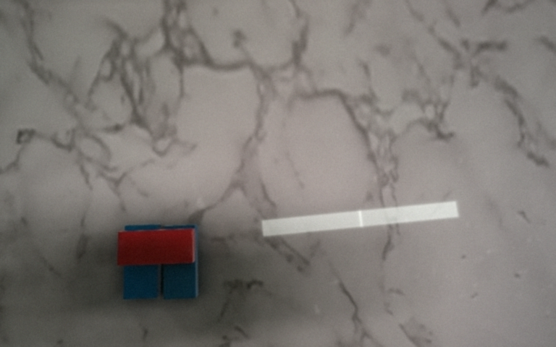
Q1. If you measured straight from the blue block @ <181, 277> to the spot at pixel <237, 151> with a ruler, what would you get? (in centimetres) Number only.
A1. 8.4

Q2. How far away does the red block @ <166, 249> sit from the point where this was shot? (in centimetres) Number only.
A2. 18.8

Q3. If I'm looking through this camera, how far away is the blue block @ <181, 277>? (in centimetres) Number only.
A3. 19.3

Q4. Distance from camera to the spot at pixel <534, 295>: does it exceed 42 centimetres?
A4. no

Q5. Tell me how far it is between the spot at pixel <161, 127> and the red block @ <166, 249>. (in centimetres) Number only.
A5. 7.8

